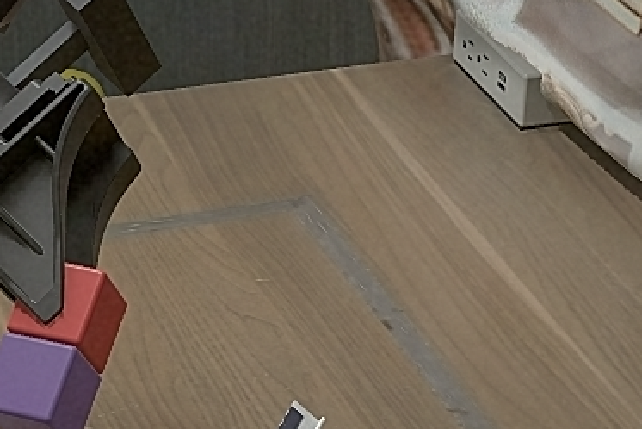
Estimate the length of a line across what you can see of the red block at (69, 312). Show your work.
True size ≈ 4.1 cm
Endpoints: (56, 342), (90, 269)
Apparent size = √((90 − 56)² + (342 − 269)²) = 81 px
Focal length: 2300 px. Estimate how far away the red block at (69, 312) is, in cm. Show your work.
Depth = focal length × true size ÷ apparent size = 2300 × 4.1 ÷ 81 = 116.4 cm
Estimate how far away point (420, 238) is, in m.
1.623
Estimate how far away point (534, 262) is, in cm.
159.5
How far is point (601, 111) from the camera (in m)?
1.678
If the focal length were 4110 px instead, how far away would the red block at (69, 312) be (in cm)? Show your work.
Depth = focal length × true size ÷ apparent size = 4110 × 4.1 ÷ 81 = 208.0 cm
